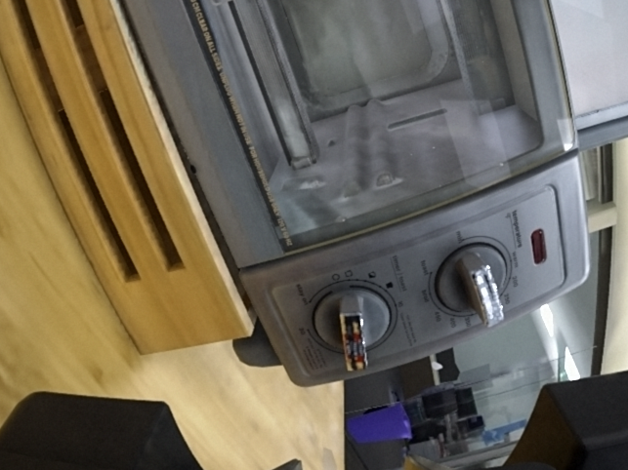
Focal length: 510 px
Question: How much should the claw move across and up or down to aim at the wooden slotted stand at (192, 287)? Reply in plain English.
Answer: Translate 2.8 inches left and 0.5 inches up.

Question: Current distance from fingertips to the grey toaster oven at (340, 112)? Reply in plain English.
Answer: About 5.2 inches straight-line.

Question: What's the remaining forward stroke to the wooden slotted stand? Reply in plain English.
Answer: Roughly 3.6 inches.

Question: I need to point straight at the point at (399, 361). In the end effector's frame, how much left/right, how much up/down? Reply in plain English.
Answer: You'd move 1.1 inches right and 1.3 inches down.

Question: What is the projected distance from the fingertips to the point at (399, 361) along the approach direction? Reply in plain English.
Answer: I'd say 3.8 inches.

